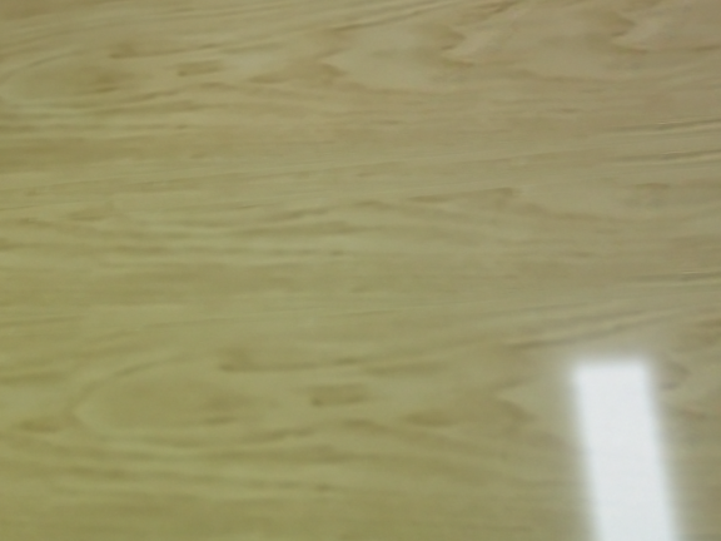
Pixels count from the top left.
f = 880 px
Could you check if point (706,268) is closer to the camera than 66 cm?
Yes.
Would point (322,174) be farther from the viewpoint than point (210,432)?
Yes.
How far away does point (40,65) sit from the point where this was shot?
43.1 cm.
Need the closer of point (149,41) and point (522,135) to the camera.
Point (522,135).
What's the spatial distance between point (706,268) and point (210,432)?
19.4 cm.
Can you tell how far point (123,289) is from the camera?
36.1 cm.
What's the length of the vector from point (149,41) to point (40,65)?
5.6 cm.
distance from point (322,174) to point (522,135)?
8.6 cm.
